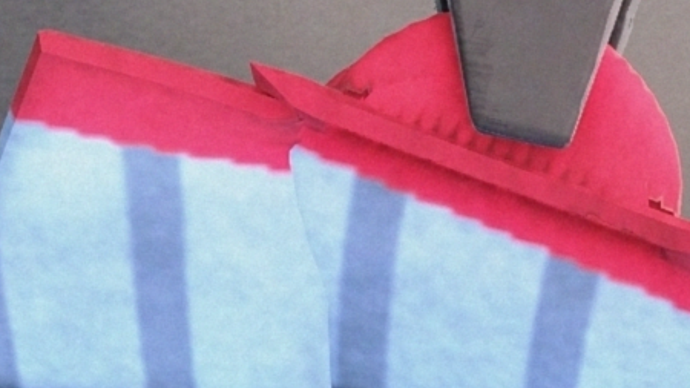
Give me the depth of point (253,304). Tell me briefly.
Seen from the camera, point (253,304) lies at a depth of 41.5 cm.

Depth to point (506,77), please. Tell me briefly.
The depth of point (506,77) is 38.2 cm.

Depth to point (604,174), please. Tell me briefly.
Point (604,174) has a depth from the camera of 38.5 cm.

